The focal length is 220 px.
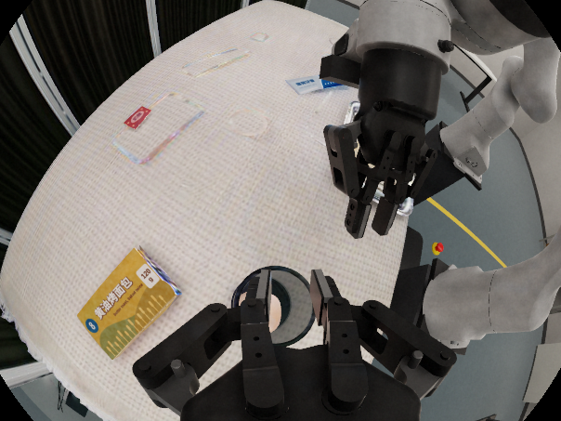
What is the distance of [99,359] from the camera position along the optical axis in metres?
0.205

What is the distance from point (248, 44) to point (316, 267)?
1.989ft

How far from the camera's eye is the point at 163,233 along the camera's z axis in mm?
300

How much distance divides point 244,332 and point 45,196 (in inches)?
19.13

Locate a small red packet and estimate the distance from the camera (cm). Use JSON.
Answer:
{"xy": [143, 112], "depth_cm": 35.3}

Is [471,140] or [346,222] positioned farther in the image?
[471,140]

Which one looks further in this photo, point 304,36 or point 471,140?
point 304,36

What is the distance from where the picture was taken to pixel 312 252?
13.34 inches

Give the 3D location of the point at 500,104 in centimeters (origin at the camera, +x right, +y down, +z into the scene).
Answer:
(56.6, -27.1, 32.4)

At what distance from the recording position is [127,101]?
1.200ft

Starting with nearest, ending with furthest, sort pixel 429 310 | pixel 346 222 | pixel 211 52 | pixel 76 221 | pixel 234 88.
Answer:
pixel 346 222
pixel 76 221
pixel 429 310
pixel 234 88
pixel 211 52

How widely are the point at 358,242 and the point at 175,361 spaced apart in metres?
0.344

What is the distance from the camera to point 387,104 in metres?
0.150

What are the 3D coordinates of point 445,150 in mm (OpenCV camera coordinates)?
(483, -176, 512)

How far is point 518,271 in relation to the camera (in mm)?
179

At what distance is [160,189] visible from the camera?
321 mm

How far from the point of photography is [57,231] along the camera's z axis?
0.250 m

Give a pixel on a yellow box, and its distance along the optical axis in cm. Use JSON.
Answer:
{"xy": [139, 282], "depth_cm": 24.7}
